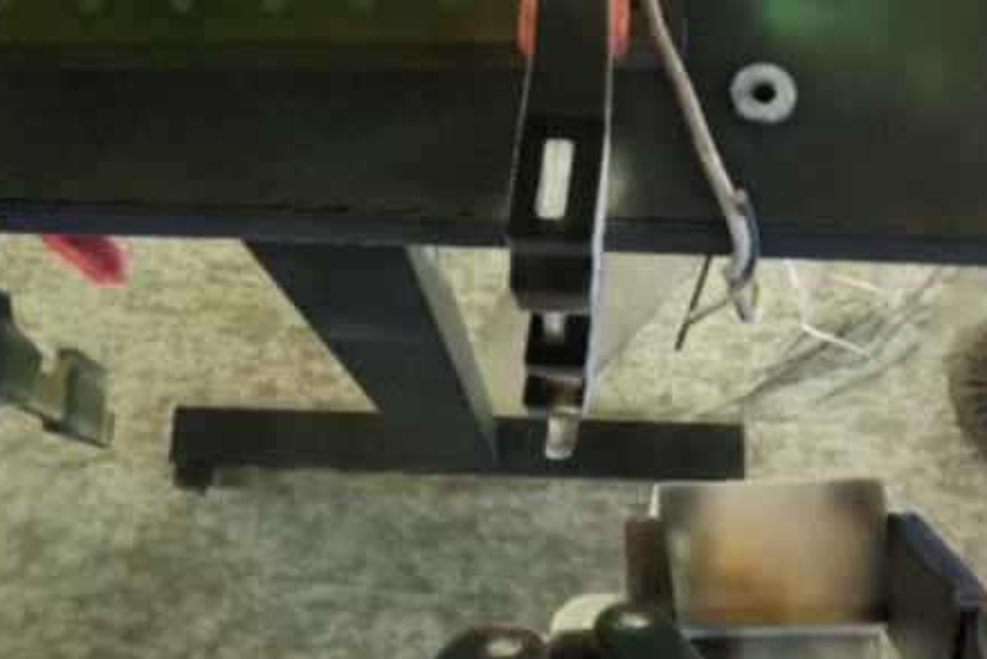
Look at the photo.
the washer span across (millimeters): 19
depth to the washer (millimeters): 253
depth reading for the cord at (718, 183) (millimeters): 228
